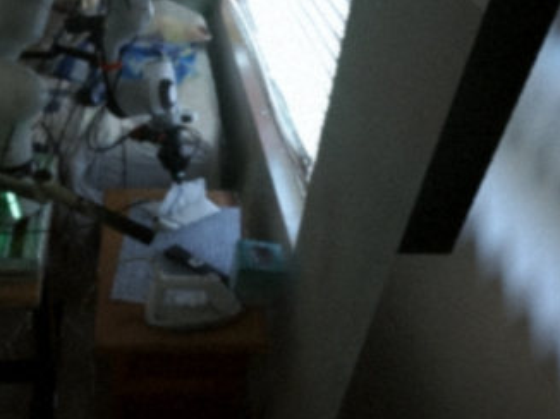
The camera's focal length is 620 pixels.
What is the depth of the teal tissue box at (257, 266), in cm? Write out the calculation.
Real size ≈ 16.6 cm
Edge pixels: (252, 307), (261, 242)
Size in pixels = √((261 − 252)² + (307 − 242)²) = 66 px
Distance from the camera = focal length × real size ÷ size in pixels = 620 × 16.6 ÷ 66 = 155.9 cm
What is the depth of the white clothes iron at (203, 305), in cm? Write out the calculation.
Real size ≈ 25.4 cm
Edge pixels: (145, 293), (245, 314)
Size in pixels = √((245 − 145)² + (314 − 293)²) = 102 px
Distance from the camera = focal length × real size ÷ size in pixels = 620 × 25.4 ÷ 102 = 154.4 cm
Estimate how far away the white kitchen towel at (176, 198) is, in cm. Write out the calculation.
Real size ≈ 12.0 cm
Edge pixels: (171, 185), (187, 223)
Size in pixels = √((187 − 171)² + (223 − 185)²) = 41 px
Distance from the camera = focal length × real size ÷ size in pixels = 620 × 12.0 ÷ 41 = 181.5 cm
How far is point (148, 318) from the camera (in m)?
1.46
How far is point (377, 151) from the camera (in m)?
1.06
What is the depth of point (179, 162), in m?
1.80
